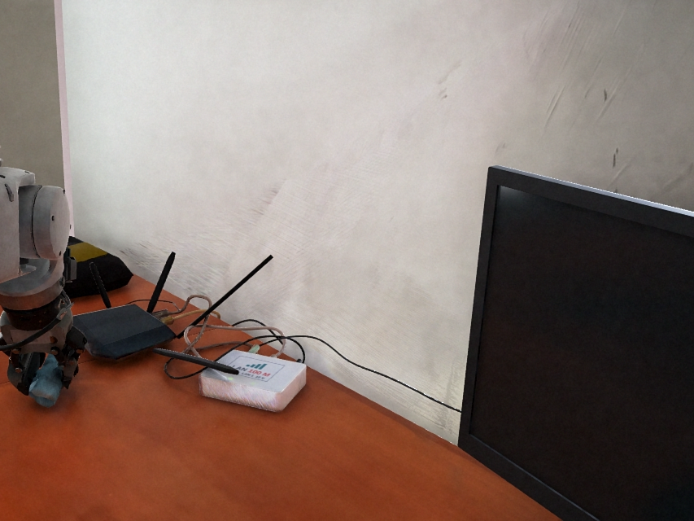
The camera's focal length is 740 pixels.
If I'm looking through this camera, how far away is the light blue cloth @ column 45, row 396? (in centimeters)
Approximately 87.6 centimeters
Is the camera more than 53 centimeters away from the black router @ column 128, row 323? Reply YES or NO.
YES
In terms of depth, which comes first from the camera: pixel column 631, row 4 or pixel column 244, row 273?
Pixel column 631, row 4
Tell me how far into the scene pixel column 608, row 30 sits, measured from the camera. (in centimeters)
Approximately 65.8 centimeters
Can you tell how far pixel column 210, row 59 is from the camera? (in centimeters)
Approximately 114.9 centimeters
